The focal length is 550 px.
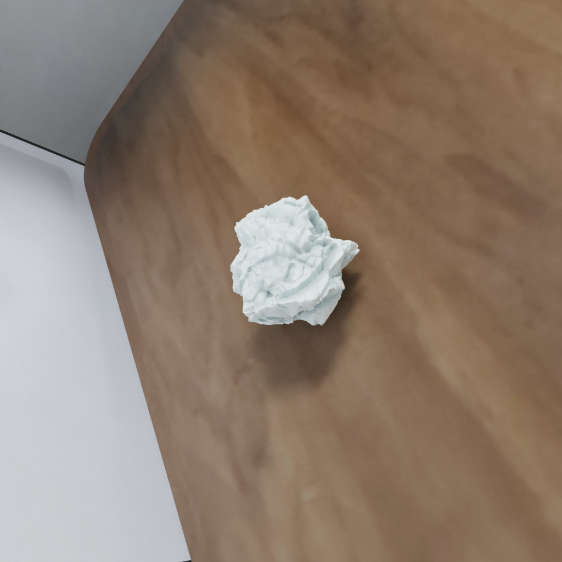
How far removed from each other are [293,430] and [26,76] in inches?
16.97

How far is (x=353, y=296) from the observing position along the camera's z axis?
31.0 centimetres

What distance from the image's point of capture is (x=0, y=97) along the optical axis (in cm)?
52.9

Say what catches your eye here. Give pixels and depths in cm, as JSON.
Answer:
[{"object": "crumpled paper", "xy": [285, 237], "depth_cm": 26.3}]

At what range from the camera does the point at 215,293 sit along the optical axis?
1.285ft

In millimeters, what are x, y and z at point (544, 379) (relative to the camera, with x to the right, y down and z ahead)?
(112, 42, 233)

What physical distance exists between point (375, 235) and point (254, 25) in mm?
232

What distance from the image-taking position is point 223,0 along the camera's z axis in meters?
0.478

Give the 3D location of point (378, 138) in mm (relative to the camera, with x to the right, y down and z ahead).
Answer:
(58, -85, 325)

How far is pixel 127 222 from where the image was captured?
1.637ft

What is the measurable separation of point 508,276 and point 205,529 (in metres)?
0.238

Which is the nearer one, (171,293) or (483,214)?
(483,214)

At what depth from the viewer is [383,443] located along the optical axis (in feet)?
0.906

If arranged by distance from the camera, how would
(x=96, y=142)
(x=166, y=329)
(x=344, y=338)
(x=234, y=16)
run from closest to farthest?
(x=344, y=338)
(x=166, y=329)
(x=234, y=16)
(x=96, y=142)

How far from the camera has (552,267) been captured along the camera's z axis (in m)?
0.242

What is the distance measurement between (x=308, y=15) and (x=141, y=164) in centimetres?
20.3

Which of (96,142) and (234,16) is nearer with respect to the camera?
(234,16)

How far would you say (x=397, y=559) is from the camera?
0.257m
